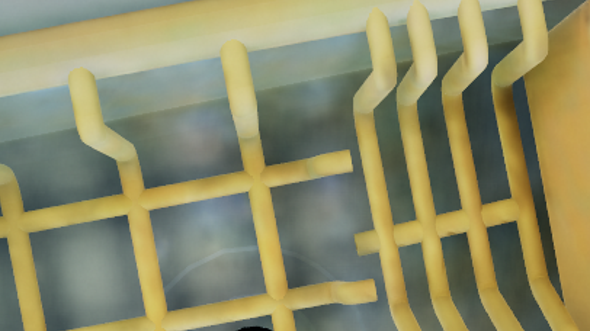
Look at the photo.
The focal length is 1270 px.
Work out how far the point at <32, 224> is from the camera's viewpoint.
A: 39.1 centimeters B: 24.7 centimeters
B
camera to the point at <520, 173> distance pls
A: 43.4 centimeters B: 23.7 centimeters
B
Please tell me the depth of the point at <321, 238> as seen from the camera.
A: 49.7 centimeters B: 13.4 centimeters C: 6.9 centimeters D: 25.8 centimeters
D
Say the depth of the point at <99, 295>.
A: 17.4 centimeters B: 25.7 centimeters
B
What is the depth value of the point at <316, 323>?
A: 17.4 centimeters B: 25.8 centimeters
B
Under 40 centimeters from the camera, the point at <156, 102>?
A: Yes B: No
A
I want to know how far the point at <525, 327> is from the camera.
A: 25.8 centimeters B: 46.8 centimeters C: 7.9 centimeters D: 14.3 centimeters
A
